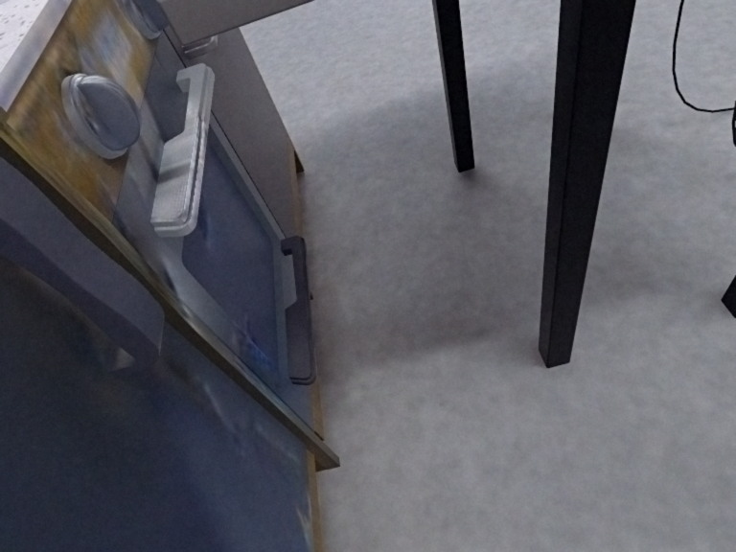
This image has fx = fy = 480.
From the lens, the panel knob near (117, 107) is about 316 millimetres away.
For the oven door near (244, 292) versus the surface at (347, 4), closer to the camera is the oven door near (244, 292).
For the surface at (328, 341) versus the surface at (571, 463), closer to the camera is the surface at (571, 463).
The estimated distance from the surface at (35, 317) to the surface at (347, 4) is 1648 millimetres.
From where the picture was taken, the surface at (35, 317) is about 245 millimetres away.
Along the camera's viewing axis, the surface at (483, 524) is 605 millimetres out.
